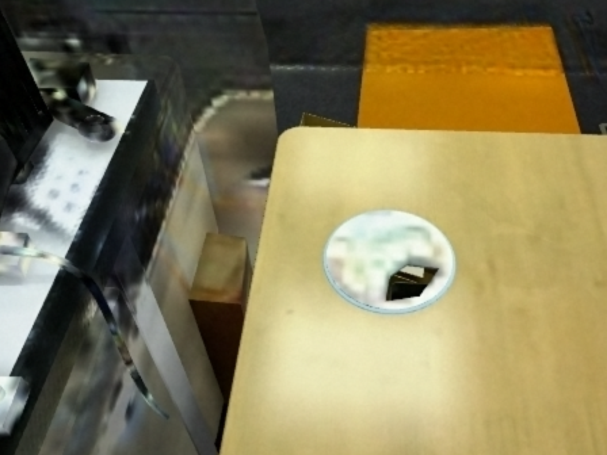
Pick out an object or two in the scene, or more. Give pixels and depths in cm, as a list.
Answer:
- oval disc (367, 276): 42.8 cm

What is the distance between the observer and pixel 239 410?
370 mm

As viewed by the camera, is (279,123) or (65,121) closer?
(65,121)

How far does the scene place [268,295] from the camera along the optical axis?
16.71 inches

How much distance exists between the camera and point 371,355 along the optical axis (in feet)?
1.28

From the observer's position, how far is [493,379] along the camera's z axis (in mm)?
375

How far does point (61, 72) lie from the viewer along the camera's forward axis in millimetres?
493

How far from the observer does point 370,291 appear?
0.42 metres

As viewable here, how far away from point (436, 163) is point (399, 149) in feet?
0.11

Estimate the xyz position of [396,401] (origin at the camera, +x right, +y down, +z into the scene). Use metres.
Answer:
(0.056, 0.105, 0.369)

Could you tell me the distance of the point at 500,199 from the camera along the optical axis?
473 mm

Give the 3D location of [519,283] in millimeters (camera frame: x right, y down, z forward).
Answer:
(149, 39, 421)

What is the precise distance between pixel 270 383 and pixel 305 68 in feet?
5.45

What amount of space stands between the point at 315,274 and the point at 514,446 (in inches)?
6.64

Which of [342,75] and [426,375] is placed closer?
[426,375]

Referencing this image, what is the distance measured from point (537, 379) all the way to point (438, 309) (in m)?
0.07

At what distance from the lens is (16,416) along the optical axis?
12.76 inches

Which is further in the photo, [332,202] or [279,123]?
[279,123]
